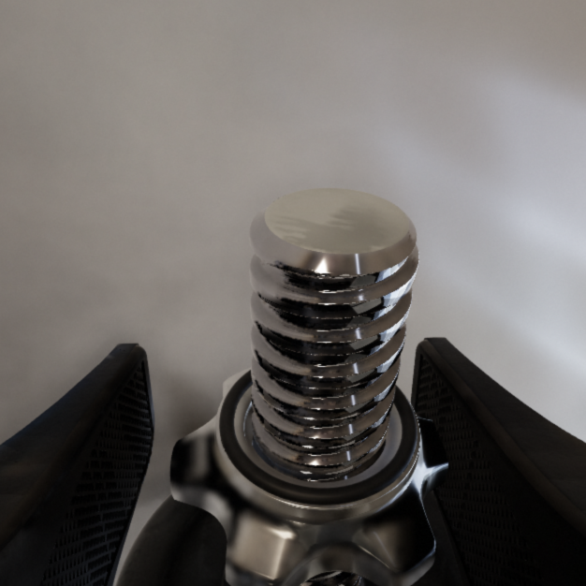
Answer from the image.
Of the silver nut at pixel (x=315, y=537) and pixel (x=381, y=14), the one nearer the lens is the silver nut at pixel (x=315, y=537).
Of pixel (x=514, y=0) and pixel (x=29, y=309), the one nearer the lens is pixel (x=29, y=309).
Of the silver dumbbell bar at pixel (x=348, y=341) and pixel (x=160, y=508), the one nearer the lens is the silver dumbbell bar at pixel (x=348, y=341).
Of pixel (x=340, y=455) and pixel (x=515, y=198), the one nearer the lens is pixel (x=340, y=455).
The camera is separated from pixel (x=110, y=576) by 9.6 centimeters.
